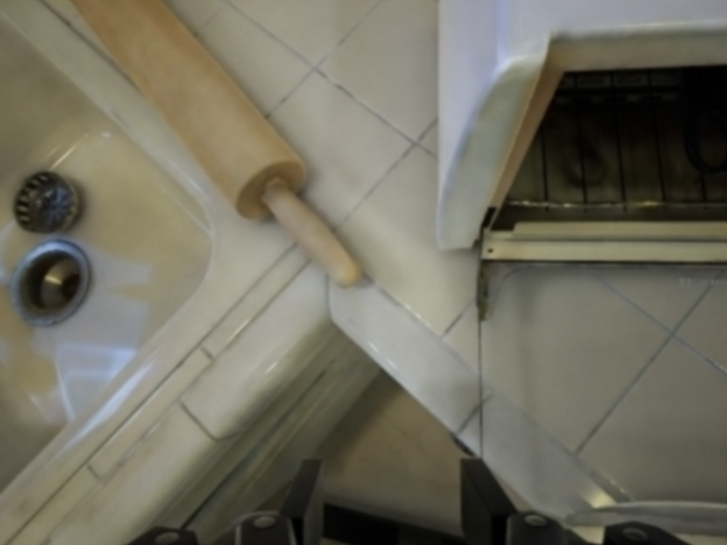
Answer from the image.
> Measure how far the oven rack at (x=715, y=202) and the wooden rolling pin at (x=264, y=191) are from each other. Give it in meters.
0.268
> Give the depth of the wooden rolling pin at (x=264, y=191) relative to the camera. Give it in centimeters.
29.9
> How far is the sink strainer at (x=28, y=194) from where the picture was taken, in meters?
0.598
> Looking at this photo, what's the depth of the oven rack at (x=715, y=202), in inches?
8.7
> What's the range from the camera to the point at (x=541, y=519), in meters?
0.091
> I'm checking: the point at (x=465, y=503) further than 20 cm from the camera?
No.
